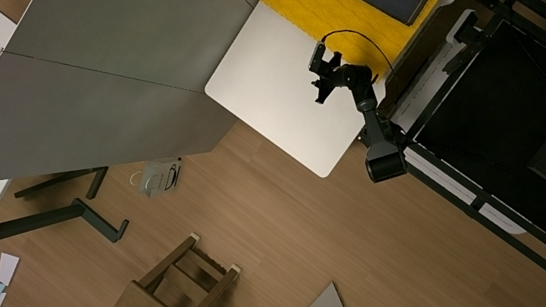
depth reading for the spot at (x=194, y=21): 4.1 feet.
the spot at (x=414, y=297) vs the spot at (x=393, y=7) depth delta: 2.6 feet.
distance from camera to the paper bag at (x=157, y=181): 7.1 feet.
the paper bag at (x=157, y=181)–the spot at (x=341, y=101) distance: 3.9 feet.
the spot at (x=3, y=166) camera distance: 3.5 feet.
dist the spot at (x=194, y=21) to the spot at (x=393, y=7): 2.1 feet.
farther one between the spot at (x=410, y=201) and the spot at (x=97, y=0): The spot at (x=410, y=201).
